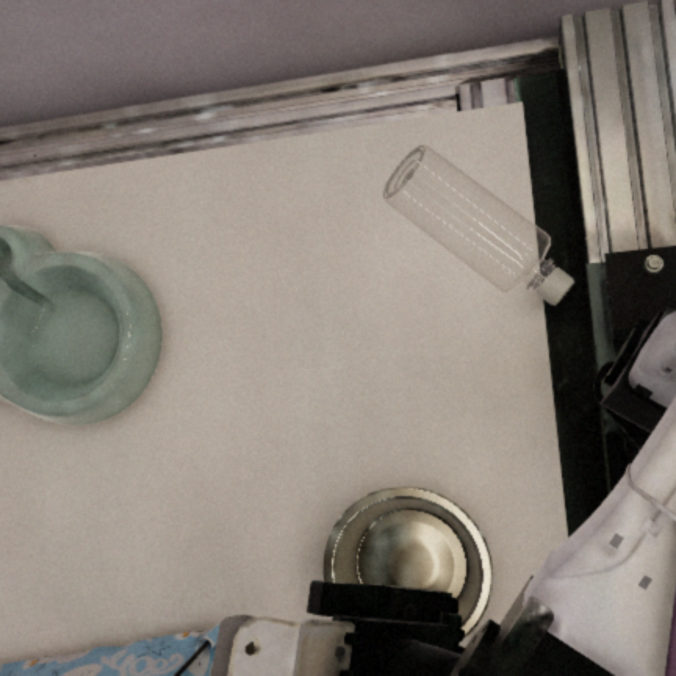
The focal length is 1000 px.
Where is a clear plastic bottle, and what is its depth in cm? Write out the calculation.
Pixel: (431, 183)
Opposite edges: (396, 167), (546, 278)
Span in pixels = √((546 − 396)² + (278 − 167)²) = 187 px
True span ≈ 14.8 cm
Depth = focal length × true span / span in pixels = 1000 × 14.8 / 187 = 79.1 cm
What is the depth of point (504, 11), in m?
0.826
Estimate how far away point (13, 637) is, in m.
0.913
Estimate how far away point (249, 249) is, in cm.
89.1
